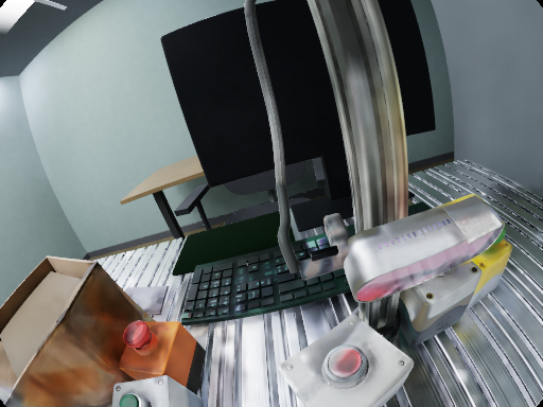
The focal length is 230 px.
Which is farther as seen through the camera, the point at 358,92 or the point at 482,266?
the point at 482,266

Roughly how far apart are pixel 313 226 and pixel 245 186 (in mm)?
789

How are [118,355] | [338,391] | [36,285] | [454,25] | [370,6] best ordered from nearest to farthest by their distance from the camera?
[370,6] < [338,391] < [118,355] < [36,285] < [454,25]

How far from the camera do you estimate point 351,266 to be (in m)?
0.09

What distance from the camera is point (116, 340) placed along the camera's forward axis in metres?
0.19

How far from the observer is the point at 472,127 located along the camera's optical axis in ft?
1.54

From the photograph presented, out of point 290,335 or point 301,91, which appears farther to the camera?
point 301,91

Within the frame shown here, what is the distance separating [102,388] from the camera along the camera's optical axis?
0.14m

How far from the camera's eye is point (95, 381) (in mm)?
136

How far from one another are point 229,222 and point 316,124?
2.736 ft

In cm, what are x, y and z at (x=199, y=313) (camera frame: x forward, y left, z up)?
(28.1, 9.8, -15.1)

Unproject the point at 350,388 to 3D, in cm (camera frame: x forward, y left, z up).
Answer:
(10.9, -5.1, -12.0)

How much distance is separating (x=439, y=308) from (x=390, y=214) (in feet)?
0.35

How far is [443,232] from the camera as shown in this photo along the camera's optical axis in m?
0.08

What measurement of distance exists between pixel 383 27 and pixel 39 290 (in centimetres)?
50.8

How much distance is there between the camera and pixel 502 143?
14.64 inches

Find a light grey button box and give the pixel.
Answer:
[345, 367]

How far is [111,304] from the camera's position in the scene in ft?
0.68
